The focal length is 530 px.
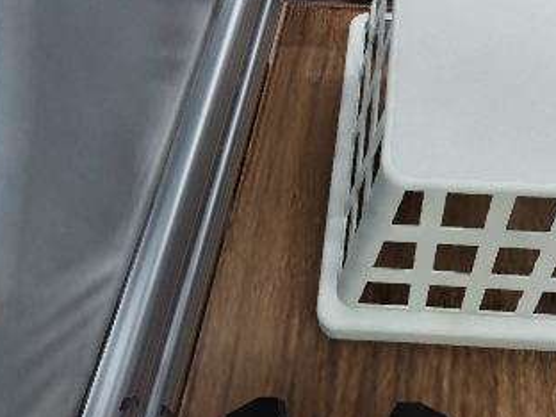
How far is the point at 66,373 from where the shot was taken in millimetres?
127

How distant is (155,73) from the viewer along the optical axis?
161 mm

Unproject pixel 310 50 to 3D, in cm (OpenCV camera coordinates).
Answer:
(1.8, -6.8, 24.6)

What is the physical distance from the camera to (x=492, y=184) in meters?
0.12

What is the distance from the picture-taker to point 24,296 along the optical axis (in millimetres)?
112

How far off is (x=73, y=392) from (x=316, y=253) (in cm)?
9.2

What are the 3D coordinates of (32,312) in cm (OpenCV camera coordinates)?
(-4.9, 2.3, 11.5)

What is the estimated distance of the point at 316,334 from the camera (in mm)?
174

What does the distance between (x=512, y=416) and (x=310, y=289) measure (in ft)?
0.26

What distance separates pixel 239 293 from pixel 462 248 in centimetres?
8.1

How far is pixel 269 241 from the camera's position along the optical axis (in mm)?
196

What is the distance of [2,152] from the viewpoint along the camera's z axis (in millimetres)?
107

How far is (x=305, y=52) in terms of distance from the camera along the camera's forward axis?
0.24 metres
